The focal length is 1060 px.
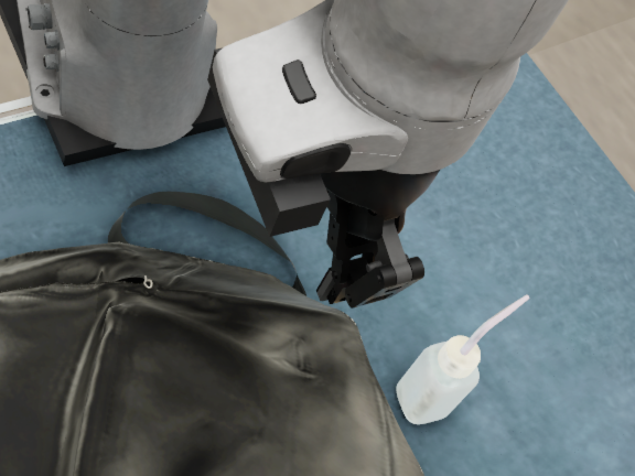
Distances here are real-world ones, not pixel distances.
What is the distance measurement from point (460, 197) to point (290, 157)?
0.625 metres

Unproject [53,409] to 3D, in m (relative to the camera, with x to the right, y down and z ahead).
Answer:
(-0.201, 0.130, 0.816)

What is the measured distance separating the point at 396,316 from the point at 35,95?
38.8 centimetres

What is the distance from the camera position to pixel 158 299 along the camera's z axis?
2.811 ft

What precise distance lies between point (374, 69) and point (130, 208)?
562mm

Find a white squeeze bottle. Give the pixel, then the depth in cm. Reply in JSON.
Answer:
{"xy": [442, 393], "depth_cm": 86.3}

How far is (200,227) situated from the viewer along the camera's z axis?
3.210 ft

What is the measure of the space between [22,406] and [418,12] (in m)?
0.529

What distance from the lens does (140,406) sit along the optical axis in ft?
2.629

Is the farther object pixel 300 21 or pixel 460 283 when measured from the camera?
pixel 460 283

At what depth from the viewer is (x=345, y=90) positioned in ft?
1.524

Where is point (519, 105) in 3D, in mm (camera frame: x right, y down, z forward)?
(219, -144, 1148)

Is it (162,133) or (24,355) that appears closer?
(24,355)

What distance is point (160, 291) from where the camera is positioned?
0.860m

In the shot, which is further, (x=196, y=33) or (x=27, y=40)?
(x=27, y=40)

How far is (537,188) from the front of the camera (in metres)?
1.094

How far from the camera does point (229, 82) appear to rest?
473mm

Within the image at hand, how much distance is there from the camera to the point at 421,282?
1.003 m
